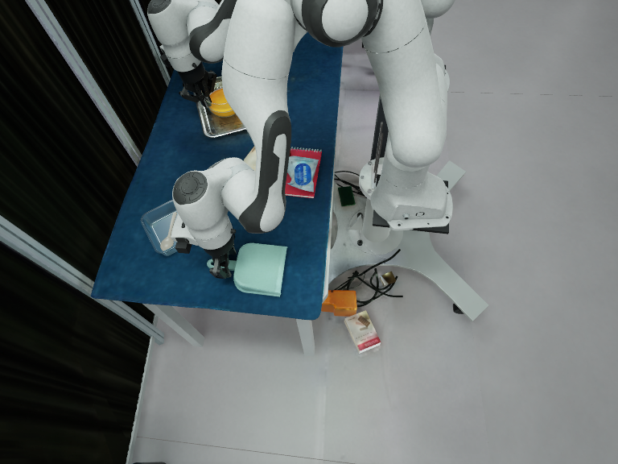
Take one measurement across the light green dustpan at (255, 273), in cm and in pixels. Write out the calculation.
Physical size ≈ 13.3 cm
Endpoints: (253, 293), (259, 244)
Size in pixels = √((259 − 253)² + (293 − 244)²) = 49 px
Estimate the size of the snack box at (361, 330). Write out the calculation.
Physical size ≈ 14.8 cm
Endpoints: (354, 315), (370, 348)
Size in pixels = √((370 − 354)² + (348 − 315)²) = 37 px
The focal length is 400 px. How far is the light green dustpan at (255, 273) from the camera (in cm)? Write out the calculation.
Depth = focal length × physical size ÷ size in pixels = 400 × 13.3 ÷ 49 = 108.6 cm
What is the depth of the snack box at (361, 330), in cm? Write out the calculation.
Depth = focal length × physical size ÷ size in pixels = 400 × 14.8 ÷ 37 = 160.0 cm
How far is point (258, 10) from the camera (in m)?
0.57
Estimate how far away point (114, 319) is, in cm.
132.0
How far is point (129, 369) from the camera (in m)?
1.42
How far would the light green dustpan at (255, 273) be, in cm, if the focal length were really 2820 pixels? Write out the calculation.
Depth = focal length × physical size ÷ size in pixels = 2820 × 13.3 ÷ 49 = 765.4 cm
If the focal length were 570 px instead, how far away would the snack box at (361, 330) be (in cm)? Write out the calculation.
Depth = focal length × physical size ÷ size in pixels = 570 × 14.8 ÷ 37 = 228.0 cm
